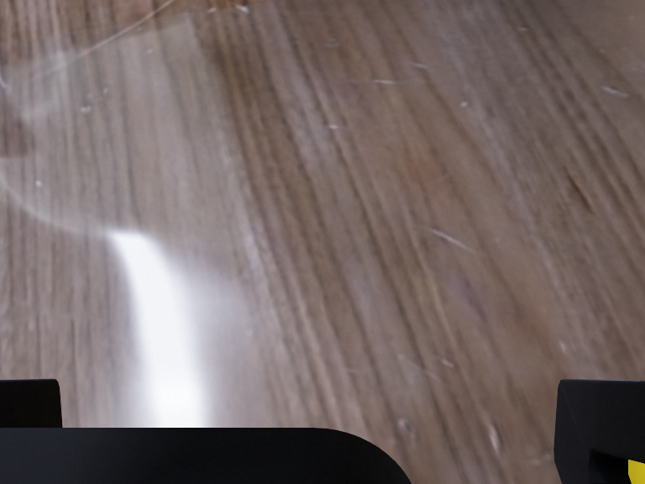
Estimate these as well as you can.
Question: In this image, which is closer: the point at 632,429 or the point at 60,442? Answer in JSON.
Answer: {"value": "point at 60,442"}

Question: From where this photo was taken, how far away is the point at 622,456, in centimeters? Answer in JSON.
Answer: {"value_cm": 9.2}

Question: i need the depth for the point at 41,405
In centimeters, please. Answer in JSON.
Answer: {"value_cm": 10.9}

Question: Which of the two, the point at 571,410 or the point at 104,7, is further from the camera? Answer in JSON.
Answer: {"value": "point at 104,7"}

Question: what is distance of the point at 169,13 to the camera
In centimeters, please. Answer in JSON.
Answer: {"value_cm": 28.2}

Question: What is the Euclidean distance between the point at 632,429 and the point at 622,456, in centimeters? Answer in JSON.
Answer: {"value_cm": 0.5}

